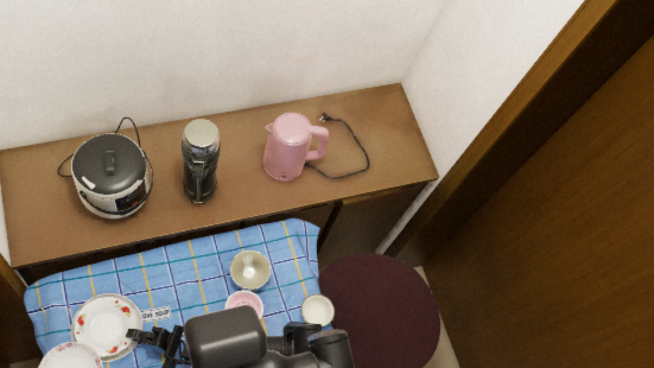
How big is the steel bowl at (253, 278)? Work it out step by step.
Real size ~ 12.9 cm
Edges: (250, 250), (250, 290)
Size in the image = 290 - 250 = 40 px
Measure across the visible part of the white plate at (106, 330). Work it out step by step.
Real size ~ 18.0 cm
Edges: (81, 308), (131, 341)
Size in the image = sqrt((131 - 81)**2 + (341 - 308)**2) = 60 px
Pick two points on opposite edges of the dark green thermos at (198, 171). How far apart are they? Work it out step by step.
Real size ~ 10.2 cm
Edges: (184, 171), (216, 173)
Size in the image = sqrt((216 - 184)**2 + (173 - 171)**2) = 32 px
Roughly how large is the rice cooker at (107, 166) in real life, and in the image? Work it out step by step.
Real size ~ 25.9 cm
Edges: (93, 137), (131, 213)
Size in the image = sqrt((131 - 93)**2 + (213 - 137)**2) = 85 px
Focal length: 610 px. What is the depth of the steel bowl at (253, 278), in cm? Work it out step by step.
Distance from the camera = focal length * real size / size in the image = 610 * 12.9 / 40 = 196.7 cm
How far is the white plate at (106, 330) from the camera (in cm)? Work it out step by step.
Distance from the camera = focal length * real size / size in the image = 610 * 18.0 / 60 = 183.0 cm
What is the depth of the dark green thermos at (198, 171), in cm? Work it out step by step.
Distance from the camera = focal length * real size / size in the image = 610 * 10.2 / 32 = 194.4 cm
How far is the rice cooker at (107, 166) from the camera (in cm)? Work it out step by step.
Distance from the camera = focal length * real size / size in the image = 610 * 25.9 / 85 = 185.9 cm
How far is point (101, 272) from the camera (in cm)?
192.6
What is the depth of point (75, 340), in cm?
182.7
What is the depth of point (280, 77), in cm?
209.3
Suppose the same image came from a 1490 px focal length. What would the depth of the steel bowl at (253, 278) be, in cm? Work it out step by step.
Distance from the camera = focal length * real size / size in the image = 1490 * 12.9 / 40 = 480.5 cm
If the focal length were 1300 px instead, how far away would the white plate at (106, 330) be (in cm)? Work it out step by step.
Distance from the camera = focal length * real size / size in the image = 1300 * 18.0 / 60 = 390.0 cm
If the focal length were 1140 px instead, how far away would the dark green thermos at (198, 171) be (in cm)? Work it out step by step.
Distance from the camera = focal length * real size / size in the image = 1140 * 10.2 / 32 = 363.4 cm
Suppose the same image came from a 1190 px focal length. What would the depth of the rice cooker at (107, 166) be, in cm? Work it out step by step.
Distance from the camera = focal length * real size / size in the image = 1190 * 25.9 / 85 = 362.6 cm
